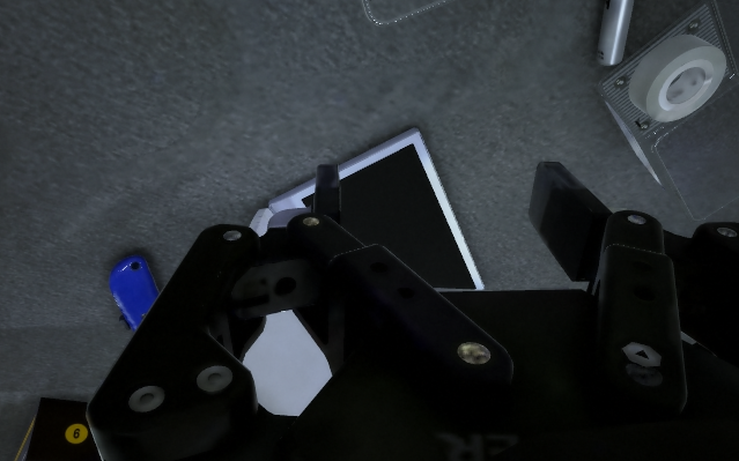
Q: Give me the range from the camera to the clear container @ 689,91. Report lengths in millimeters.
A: 287
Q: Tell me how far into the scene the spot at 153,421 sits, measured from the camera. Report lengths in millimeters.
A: 69
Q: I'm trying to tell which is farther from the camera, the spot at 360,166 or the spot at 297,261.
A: spot at 360,166
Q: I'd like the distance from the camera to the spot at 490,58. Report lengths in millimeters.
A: 315
